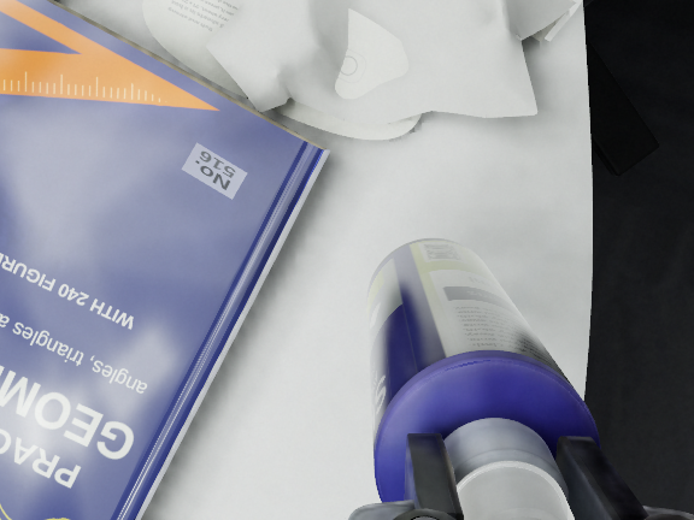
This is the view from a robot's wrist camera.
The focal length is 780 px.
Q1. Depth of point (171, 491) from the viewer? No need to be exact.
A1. 41cm

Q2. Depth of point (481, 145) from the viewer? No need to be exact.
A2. 39cm

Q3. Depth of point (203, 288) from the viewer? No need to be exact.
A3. 35cm

